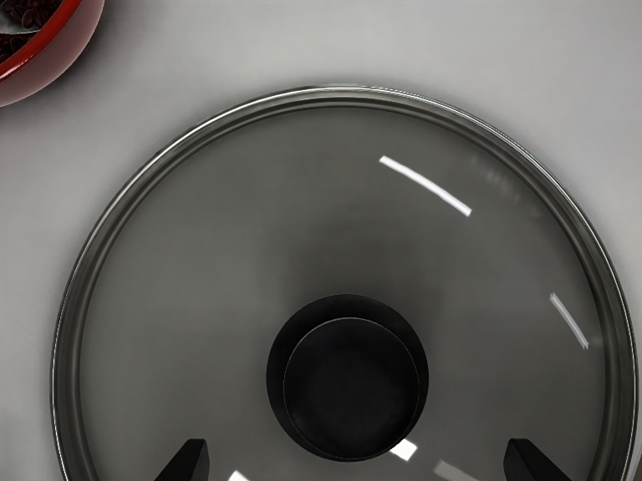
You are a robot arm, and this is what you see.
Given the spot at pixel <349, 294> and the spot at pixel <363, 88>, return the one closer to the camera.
spot at pixel <349, 294>
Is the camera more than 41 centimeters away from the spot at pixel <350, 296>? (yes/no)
no
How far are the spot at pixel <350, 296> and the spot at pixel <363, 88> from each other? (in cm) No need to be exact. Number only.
9
